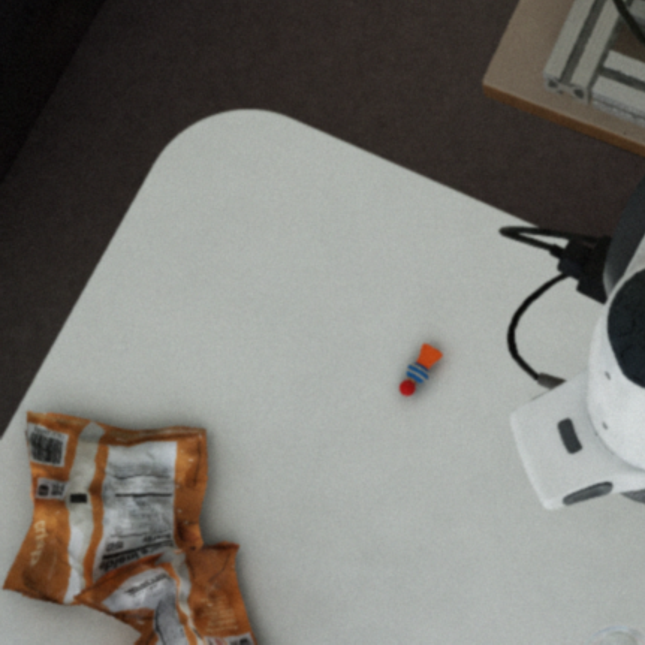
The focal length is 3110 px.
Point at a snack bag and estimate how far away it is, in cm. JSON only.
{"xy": [153, 490], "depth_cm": 228.3}
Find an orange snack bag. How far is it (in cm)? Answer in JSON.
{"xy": [208, 575], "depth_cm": 225.9}
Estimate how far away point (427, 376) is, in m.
2.33
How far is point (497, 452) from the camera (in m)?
2.32
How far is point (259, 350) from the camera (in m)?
2.35
